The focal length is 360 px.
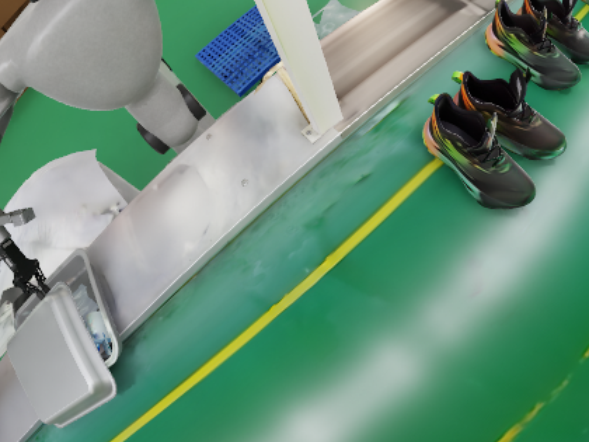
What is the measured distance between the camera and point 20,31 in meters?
0.398

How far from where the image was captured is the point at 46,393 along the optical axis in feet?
2.025

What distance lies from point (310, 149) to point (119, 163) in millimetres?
1594

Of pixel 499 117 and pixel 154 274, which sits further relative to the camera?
pixel 154 274

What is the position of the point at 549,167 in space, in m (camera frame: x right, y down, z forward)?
(0.484, -0.094, 0.550)

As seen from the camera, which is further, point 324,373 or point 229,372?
point 229,372

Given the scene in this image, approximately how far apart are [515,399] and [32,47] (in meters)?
0.961

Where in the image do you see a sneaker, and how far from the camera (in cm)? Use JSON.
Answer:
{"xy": [516, 48], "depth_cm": 58.1}

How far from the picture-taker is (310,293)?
621mm

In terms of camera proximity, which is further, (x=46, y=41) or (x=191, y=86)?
(x=191, y=86)

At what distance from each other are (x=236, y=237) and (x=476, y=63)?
637 millimetres

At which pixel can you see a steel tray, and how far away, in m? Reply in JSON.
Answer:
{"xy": [63, 380], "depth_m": 0.595}

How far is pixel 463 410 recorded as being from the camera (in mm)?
487

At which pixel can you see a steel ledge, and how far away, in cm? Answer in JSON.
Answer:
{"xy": [129, 267], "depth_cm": 71.7}

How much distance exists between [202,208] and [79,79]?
34.4cm

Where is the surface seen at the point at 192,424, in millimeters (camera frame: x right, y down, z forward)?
(-212, 400, 610)

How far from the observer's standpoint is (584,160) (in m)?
0.528

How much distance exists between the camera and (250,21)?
1901mm

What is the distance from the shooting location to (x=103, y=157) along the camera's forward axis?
193.1cm

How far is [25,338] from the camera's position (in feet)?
2.083
